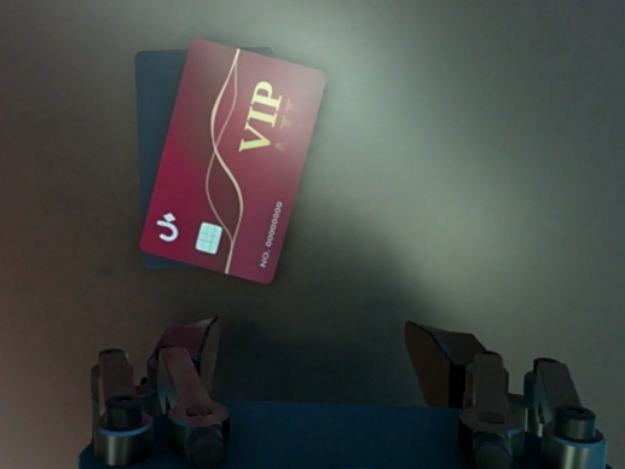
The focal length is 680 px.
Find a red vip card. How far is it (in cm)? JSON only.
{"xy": [248, 121], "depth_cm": 26.3}
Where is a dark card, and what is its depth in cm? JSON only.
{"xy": [157, 111], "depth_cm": 26.6}
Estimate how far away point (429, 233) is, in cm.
26.9
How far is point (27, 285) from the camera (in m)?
0.275
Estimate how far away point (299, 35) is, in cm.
26.4
